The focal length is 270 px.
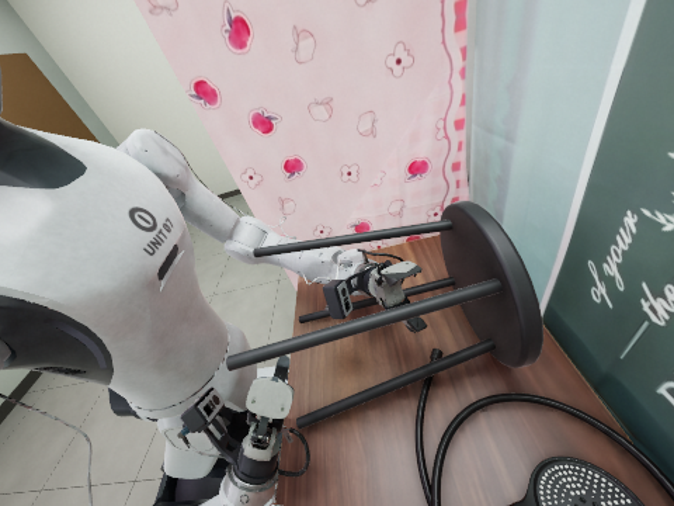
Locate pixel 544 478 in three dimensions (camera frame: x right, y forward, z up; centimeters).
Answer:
(30.7, 40.9, -33.6)

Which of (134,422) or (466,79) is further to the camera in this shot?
(134,422)

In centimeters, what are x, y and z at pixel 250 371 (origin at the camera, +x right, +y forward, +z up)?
(-21.8, 65.3, -29.6)

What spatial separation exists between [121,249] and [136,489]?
1627mm

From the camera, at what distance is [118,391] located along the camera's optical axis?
44.3 cm

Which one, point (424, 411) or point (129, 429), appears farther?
point (129, 429)

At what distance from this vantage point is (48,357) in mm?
291

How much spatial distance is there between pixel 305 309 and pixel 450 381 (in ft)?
1.394

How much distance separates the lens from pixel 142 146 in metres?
0.476

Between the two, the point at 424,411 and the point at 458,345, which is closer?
the point at 424,411

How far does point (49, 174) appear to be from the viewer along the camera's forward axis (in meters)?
0.285

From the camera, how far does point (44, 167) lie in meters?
0.286

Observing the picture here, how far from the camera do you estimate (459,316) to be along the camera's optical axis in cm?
66.0

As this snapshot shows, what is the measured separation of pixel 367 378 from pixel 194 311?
0.397 meters

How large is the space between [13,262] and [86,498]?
1.835 meters

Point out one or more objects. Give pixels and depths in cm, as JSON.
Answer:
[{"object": "stool", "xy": [478, 270], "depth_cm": 47.8}, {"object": "black shower hose", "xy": [433, 499], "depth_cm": 41.5}]

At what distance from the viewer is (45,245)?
0.836 ft

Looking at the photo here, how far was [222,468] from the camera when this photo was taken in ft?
2.694
